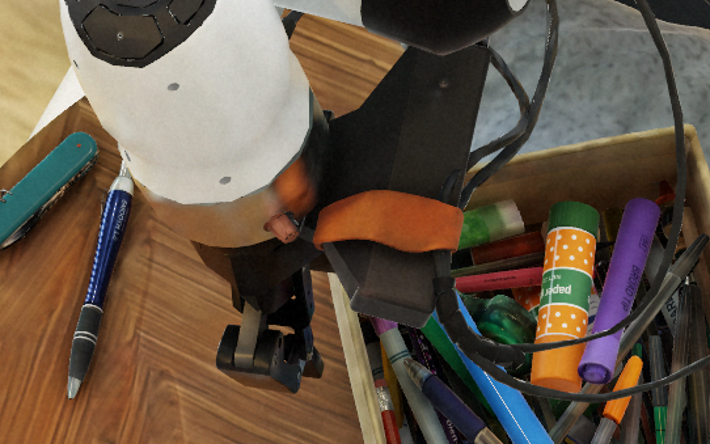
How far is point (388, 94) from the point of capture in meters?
1.42

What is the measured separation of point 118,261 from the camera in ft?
5.70

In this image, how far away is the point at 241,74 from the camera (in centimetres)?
128.8

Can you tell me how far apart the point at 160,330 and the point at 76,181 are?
9.9 cm

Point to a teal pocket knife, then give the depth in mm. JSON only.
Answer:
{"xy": [26, 201], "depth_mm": 1731}

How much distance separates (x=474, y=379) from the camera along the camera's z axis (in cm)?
163.5

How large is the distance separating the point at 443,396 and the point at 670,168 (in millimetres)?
184

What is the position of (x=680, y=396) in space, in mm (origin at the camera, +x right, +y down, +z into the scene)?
(170, 91, 1635)

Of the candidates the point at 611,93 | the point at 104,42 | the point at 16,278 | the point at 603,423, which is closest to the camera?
the point at 104,42

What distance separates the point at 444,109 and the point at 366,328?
29.2 cm

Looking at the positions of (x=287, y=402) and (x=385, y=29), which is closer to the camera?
(x=385, y=29)

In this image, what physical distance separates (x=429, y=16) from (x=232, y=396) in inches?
18.02

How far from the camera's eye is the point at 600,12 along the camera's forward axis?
234.1 centimetres

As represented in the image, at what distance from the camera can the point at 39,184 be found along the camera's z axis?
1735 millimetres

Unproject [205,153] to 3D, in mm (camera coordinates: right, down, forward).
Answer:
(-63, -29, 1318)

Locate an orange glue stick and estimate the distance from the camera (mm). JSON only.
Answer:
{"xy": [554, 309], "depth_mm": 1640}

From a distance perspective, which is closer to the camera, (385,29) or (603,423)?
(385,29)

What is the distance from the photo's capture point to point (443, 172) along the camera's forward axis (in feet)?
4.61

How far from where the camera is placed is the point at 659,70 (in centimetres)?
229.7
